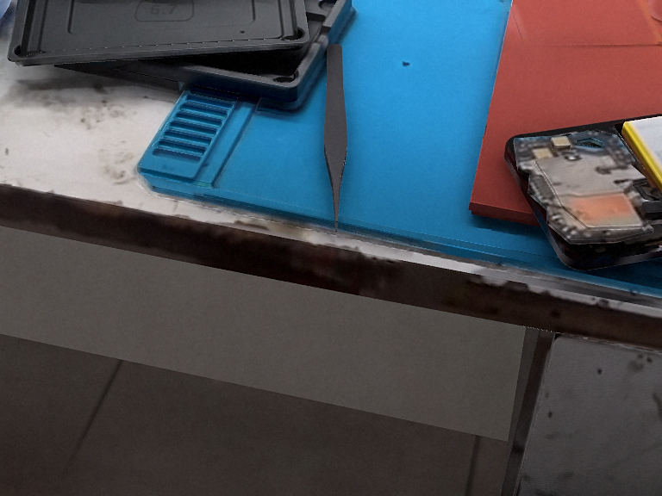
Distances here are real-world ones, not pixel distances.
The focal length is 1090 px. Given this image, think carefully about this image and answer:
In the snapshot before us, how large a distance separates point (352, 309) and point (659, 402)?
0.771 m

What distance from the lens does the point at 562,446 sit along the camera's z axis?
18.44 inches

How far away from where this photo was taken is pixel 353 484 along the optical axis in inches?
48.96

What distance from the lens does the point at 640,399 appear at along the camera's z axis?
43.6cm

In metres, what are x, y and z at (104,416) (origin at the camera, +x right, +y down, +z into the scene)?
(-0.270, 0.201, 1.304)

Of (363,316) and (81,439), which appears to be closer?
(363,316)

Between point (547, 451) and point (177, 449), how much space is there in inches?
33.72

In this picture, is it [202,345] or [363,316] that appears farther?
[202,345]

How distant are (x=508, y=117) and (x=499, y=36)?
7.4 cm

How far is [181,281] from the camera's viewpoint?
1235 mm

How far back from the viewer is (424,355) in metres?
1.221

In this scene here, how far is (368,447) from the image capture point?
1280mm

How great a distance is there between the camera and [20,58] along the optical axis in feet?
1.531

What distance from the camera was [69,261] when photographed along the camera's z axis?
125.9 cm

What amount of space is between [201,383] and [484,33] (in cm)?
89.6

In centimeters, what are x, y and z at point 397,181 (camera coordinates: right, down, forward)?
(2.7, -2.7, 44.2)

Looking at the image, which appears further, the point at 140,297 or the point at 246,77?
the point at 140,297
